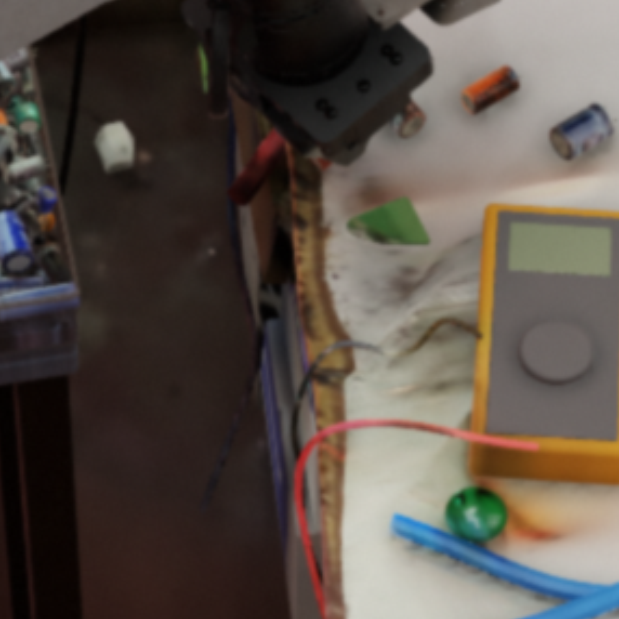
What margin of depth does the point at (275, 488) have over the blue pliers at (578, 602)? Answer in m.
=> The depth of the point at (275, 488) exceeds that of the blue pliers at (578, 602) by 0.91 m.
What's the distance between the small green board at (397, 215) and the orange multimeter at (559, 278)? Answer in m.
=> Measured in 3D, the distance from the small green board at (397, 215) to the orange multimeter at (559, 278) is 0.09 m.
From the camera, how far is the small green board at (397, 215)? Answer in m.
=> As far as I can tell, the small green board at (397, 215) is 1.91 m from the camera.
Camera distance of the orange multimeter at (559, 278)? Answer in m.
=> The scene depth at the orange multimeter at (559, 278) is 1.86 m.
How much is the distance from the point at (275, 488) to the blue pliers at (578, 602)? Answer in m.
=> Going straight from the point at (275, 488) to the blue pliers at (578, 602) covers 0.92 m.
